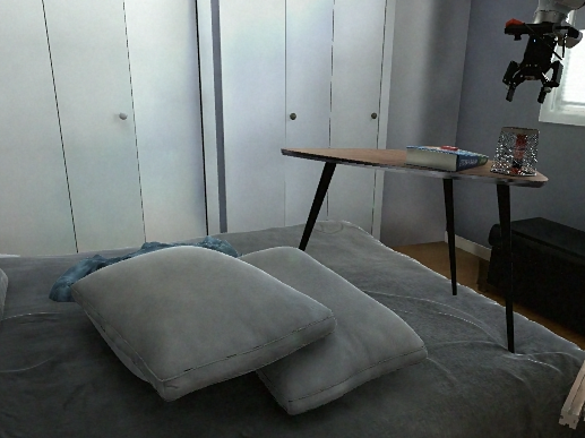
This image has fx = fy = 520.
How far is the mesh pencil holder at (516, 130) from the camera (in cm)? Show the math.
Physical size ≈ 13.0 cm
Opposite edges: (512, 176), (516, 126)
Apparent size = sqrt((516 - 512)^2 + (176 - 126)^2) = 50 px
Depth = focal length * physical size / apparent size = 520 * 13.0 / 50 = 135.2 cm
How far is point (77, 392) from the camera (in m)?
1.15
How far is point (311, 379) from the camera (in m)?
1.09
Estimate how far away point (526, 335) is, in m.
1.58
